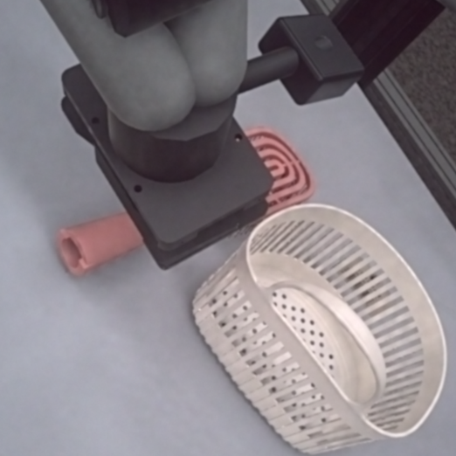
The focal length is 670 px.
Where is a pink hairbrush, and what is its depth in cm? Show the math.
Location: (100, 247)
Edge pixels: (89, 221), (108, 262)
Size in the image = √((108 − 89)² + (262 − 221)²) = 45 px
Actual size ≈ 3.0 cm
Depth = focal length × actual size ÷ size in the image = 670 × 3.0 ÷ 45 = 44.7 cm
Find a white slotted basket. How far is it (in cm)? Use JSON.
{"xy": [317, 296], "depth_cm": 35.9}
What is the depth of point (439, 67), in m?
1.943
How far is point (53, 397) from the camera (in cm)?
42.6
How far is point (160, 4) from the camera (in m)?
0.231
